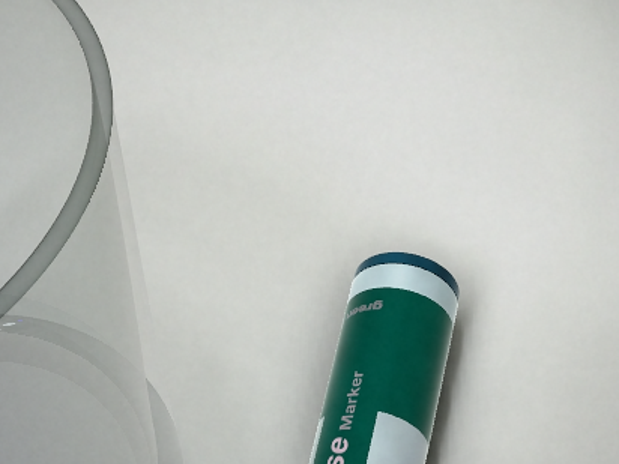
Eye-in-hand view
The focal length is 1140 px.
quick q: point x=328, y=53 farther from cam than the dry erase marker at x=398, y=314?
Yes

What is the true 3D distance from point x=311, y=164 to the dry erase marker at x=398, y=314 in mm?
Approximately 59 millimeters

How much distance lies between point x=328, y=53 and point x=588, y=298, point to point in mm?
Approximately 86 millimeters

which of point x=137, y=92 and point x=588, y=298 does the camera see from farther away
Point x=137, y=92

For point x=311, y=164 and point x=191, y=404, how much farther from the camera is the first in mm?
Approximately 37 millimeters

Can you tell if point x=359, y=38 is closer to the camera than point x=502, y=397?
No

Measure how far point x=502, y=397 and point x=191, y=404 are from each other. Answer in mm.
Approximately 55 millimeters

